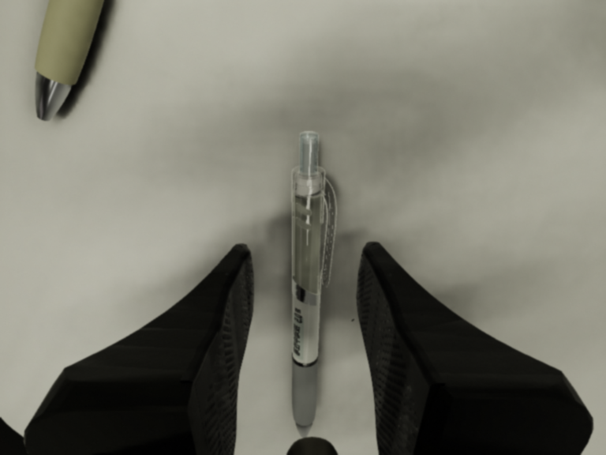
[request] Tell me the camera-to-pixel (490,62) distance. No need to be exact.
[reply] 5 in.
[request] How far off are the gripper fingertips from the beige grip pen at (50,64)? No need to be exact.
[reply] 4 in.
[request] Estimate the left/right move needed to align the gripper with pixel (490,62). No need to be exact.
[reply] 2 in right.
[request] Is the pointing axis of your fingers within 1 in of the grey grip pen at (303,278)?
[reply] Yes.
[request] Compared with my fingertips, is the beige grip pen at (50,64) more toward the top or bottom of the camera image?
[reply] Top.
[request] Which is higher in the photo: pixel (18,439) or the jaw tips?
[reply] The jaw tips.
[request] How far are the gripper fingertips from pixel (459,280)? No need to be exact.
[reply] 3 in.
